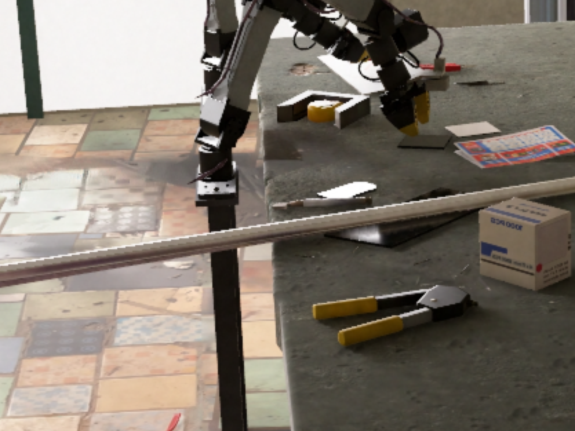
Tell me the distance from the camera to the hand riveter at (435, 306).
Options: 1.23 meters | 1.86 meters | 4.25 meters | 2.81 meters
2.81 meters
depth from camera for the white rail at (82, 262)
Options: 5.43 meters | 1.72 meters | 3.06 meters
3.06 meters
Looking at this photo, what's the depth of the printed paper flyer at (534, 146)?
Options: 3.62 meters | 5.13 meters
3.62 meters
What's the z-distance of the white carton box at (524, 252) from the camera?
Options: 4.96 meters | 2.91 meters
2.91 meters
At what distance from the camera does the spot at pixel (452, 209) appear?
Options: 1.78 meters | 3.25 meters
3.25 meters
Do you think the spot at pixel (233, 108) or the spot at pixel (537, 405) is closer to the camera?
Options: the spot at pixel (537, 405) | the spot at pixel (233, 108)
the spot at pixel (537, 405)
What depth would a depth sensor at the camera report for the spot at pixel (466, 88)?
Options: 7.72 meters | 4.08 meters
4.08 meters
